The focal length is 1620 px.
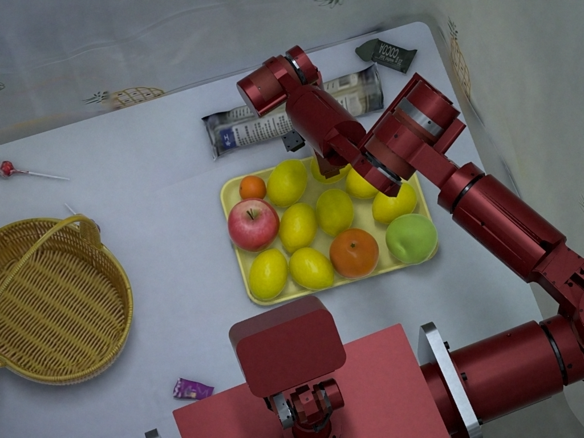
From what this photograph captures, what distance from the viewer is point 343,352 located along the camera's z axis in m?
1.700

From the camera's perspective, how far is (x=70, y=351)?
248.3 centimetres

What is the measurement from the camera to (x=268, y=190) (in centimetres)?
252.6

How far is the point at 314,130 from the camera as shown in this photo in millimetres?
2089

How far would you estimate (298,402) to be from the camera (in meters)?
1.723

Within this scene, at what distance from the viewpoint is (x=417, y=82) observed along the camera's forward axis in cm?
200.1

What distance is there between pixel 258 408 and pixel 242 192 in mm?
724

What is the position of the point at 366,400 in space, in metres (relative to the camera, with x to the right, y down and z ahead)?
(0.085, 0.208, 1.854)

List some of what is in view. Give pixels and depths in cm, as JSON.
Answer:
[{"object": "black snack bar packet", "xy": [402, 63], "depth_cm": 262.2}, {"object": "red apple", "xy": [257, 227], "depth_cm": 247.4}, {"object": "yellow lemon", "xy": [308, 260], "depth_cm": 246.1}, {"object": "red lollipop", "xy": [9, 168], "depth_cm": 258.3}, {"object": "green fruit", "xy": [408, 235], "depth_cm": 244.8}, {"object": "purple candy wrapper", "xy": [187, 390], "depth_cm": 245.2}]

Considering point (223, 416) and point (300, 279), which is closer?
point (223, 416)

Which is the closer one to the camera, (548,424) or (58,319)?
(58,319)

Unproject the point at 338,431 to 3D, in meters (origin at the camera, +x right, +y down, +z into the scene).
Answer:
(0.053, 0.241, 1.836)

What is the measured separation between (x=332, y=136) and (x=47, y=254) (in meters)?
0.664

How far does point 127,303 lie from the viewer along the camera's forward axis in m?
2.435

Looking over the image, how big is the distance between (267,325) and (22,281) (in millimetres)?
922

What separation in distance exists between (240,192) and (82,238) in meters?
0.259

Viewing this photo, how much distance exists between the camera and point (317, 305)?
67.20 inches
